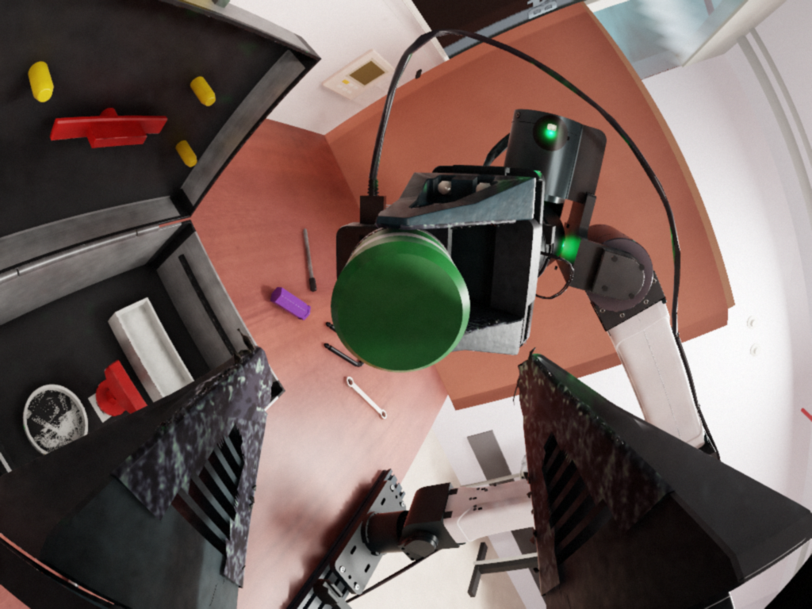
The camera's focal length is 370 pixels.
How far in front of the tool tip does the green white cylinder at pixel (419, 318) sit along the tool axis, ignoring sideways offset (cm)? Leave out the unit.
2.1

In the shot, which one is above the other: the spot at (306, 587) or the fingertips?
The fingertips.

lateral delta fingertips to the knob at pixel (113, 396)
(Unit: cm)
left 21.6

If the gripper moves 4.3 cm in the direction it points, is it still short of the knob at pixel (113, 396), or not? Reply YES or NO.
YES.

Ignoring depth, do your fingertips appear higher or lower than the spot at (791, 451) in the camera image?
Higher.

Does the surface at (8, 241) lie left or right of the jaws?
left

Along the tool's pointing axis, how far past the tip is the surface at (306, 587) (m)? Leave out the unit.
0.030

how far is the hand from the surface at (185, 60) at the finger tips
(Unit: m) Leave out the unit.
0.196

